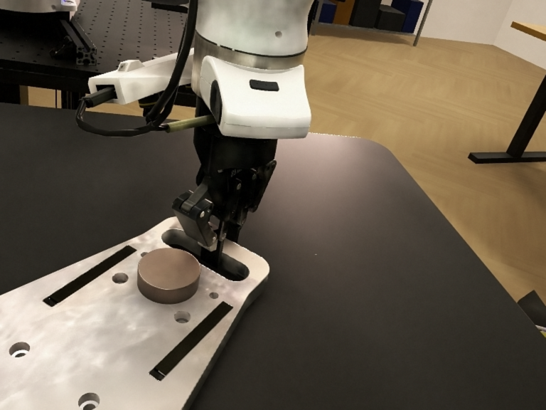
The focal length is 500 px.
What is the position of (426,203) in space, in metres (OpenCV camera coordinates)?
(0.226, -0.003, 0.733)

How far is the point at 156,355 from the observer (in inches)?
15.06

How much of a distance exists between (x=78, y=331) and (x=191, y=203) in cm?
13.3

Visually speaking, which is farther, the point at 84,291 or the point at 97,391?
the point at 84,291

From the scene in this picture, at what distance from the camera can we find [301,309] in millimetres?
492

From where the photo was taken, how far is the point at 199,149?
422 mm

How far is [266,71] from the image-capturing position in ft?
1.189

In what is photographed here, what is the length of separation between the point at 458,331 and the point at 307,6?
14.00 inches

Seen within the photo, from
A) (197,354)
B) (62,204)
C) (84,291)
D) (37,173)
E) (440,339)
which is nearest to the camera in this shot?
(197,354)

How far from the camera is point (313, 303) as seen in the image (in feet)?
1.652

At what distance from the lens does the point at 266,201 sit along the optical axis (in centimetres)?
64.7

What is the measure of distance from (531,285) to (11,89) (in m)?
1.874

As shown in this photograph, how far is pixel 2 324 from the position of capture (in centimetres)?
38.0

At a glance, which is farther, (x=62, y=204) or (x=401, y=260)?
(x=401, y=260)

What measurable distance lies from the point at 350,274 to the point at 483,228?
187.7 centimetres

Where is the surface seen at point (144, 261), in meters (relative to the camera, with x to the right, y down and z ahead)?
(-0.113, 0.050, 0.439)

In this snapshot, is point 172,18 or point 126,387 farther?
point 172,18

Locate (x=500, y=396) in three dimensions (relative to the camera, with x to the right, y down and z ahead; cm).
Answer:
(20.6, 17.4, 45.2)

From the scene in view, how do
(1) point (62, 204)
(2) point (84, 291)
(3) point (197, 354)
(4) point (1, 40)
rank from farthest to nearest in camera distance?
(4) point (1, 40)
(1) point (62, 204)
(2) point (84, 291)
(3) point (197, 354)

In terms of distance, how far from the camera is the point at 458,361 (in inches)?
18.80

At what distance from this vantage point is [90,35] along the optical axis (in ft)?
3.013

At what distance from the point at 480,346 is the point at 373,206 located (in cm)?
24.6

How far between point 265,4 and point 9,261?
0.332m
